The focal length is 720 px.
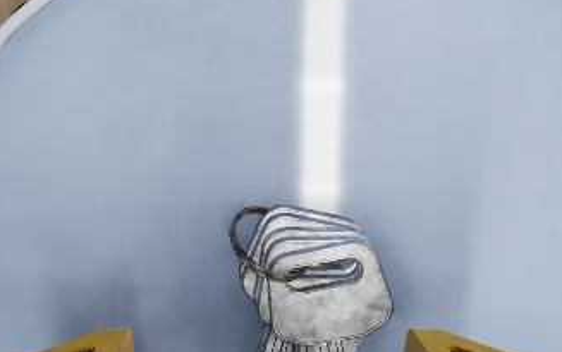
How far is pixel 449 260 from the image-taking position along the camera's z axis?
0.16 metres

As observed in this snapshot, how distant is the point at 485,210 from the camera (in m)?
0.15

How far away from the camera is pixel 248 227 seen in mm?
151

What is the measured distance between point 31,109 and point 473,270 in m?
0.10

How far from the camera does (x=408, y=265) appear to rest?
0.513ft

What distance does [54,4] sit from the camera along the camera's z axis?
0.431ft

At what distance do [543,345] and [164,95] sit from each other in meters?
0.10

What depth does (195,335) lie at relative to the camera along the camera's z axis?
0.16 meters

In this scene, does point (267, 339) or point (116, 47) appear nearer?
point (116, 47)

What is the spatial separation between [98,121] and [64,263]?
0.03m

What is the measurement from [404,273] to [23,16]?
0.09 metres

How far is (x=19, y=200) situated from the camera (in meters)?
0.15

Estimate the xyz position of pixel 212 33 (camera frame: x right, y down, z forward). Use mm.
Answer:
(-13, -27, 135)

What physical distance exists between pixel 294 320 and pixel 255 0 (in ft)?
0.21

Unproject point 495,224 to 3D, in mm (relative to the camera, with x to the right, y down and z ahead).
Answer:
(45, 10, 154)

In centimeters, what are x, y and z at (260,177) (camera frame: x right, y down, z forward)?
(-0.4, 0.0, 14.7)

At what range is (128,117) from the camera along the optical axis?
0.14m

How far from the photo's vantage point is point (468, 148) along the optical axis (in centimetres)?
14.7

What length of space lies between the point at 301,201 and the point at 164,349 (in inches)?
1.83
